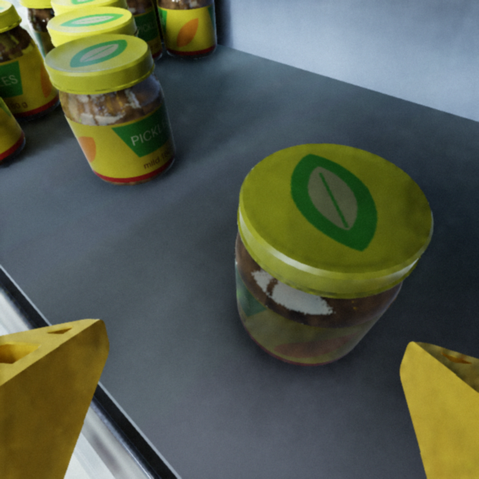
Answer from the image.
From the wrist camera, does the jar near column 355, row 206 show up left or right of the gripper?

right

For alignment with pixel column 222, row 243, what lateral step should the arm take? Measure in millimetres.

Maybe 22 millimeters left.

how much distance between gripper fingers and pixel column 41, row 238
Measure in millimetres.

I'd put it at 173 millimeters.

Find the depth of the jar near column 355, row 206. Measure in millimetres.

I'd say 96 millimeters.

How far is the jar near column 355, row 206 from the tool's pointing line, up or down, in the wrist camera image? Measure in millimetres.

37 millimeters up in the tool frame.

Where does pixel column 176, row 279 sit laterally compared with the fingertips? Measure in millimetres.

Roughly 47 millimeters left for pixel column 176, row 279.

What's the camera's distance to pixel column 222, row 243? Measure in millimetres.

That's 190 millimeters.

